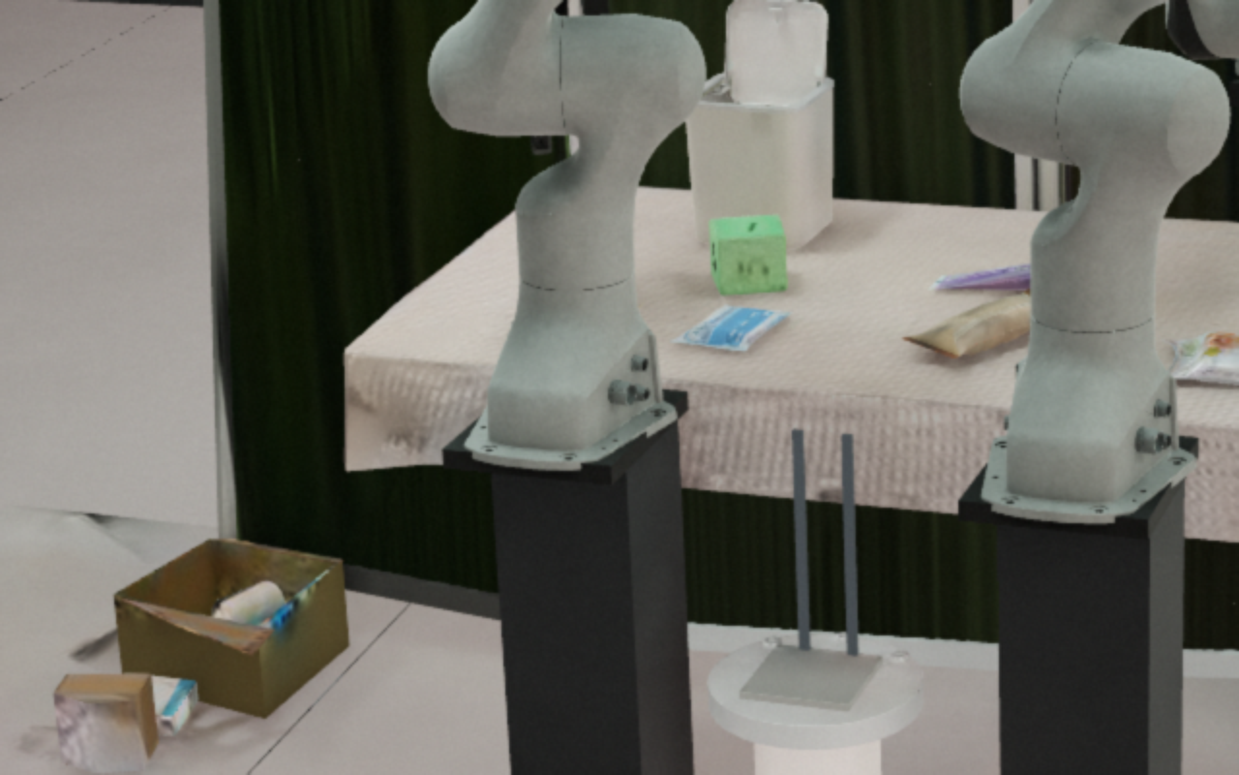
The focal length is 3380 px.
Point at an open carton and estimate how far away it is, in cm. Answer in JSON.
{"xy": [233, 653], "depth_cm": 433.7}
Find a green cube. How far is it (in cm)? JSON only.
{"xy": [742, 250], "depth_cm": 357.7}
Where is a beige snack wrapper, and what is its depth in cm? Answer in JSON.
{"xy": [984, 318], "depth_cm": 338.6}
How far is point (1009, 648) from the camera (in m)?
3.098
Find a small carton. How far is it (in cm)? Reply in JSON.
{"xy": [105, 731], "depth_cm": 419.6}
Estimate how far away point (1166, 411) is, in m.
3.004
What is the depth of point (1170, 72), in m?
2.878
